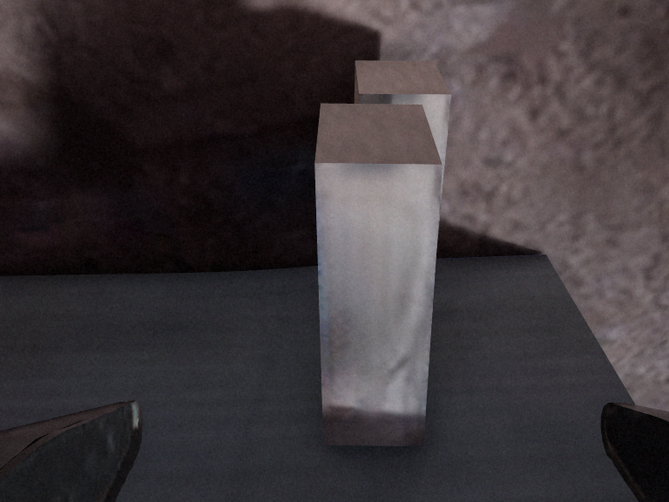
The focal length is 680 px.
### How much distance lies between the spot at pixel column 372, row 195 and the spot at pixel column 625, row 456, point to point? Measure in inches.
~2.6 in

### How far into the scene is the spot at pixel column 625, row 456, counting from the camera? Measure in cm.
Maybe 9.8 cm.

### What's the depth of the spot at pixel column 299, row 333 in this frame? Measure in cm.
Maybe 21.9 cm.

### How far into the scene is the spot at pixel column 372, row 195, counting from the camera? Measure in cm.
Estimated at 13.9 cm.

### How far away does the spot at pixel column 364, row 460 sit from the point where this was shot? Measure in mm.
Somewhere near 171 mm.

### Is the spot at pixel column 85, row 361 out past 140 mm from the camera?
yes

